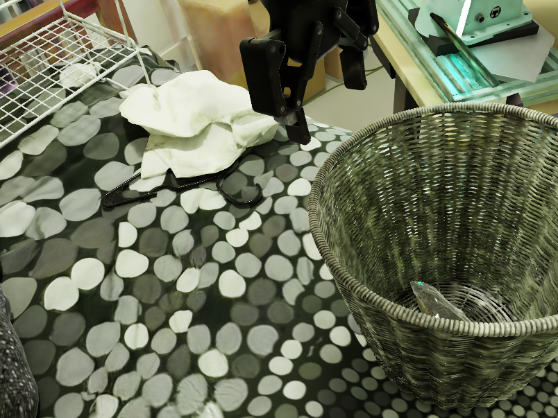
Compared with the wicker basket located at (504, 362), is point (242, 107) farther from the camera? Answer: yes
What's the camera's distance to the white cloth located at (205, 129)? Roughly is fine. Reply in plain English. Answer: 0.87 metres or so.
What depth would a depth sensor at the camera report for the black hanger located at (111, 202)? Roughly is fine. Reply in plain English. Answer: Around 0.84 metres.
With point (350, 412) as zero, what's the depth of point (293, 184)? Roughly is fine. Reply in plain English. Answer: Point (293, 184) is farther by 0.25 metres.
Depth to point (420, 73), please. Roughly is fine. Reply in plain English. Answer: About 0.97 metres from the camera.
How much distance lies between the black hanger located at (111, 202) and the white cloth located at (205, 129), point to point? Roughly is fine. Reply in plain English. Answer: Somewhere around 0.22 metres.
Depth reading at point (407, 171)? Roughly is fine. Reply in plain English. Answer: Roughly 0.55 metres.
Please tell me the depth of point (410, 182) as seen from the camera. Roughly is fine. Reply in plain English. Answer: Point (410, 182) sits about 0.56 metres away.
